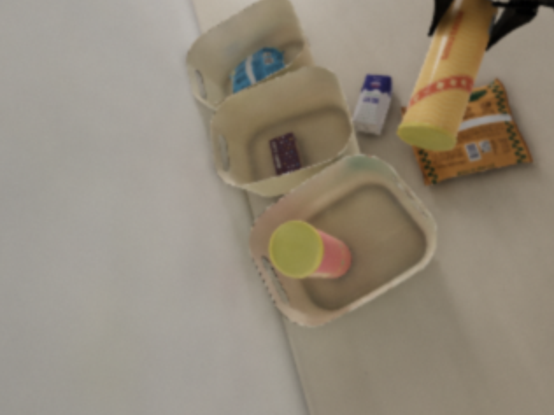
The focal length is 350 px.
**Question:** Distance between the cream bin at pixel x=276, y=16 and the orange chips can at pixel x=463, y=32 please
A) 72.0 centimetres
B) 37.1 centimetres
**Answer:** B

**Question:** Measure how far the point at x=158, y=358 and the point at x=397, y=218 are from each other.
A) 72.0 centimetres
B) 43.4 centimetres
**Answer:** B

**Question:** I want to know how far the point at x=239, y=140 is from the point at x=461, y=35.
A) 25.0 centimetres
B) 42.0 centimetres
**Answer:** B

**Question:** does the camera sit more than 100 centimetres from the cream bin at pixel x=276, y=16
A) Yes
B) No
**Answer:** B

**Question:** So which is further, the point at x=158, y=345 or the orange chips can at pixel x=463, y=32?
A) the orange chips can at pixel x=463, y=32
B) the point at x=158, y=345
**Answer:** A

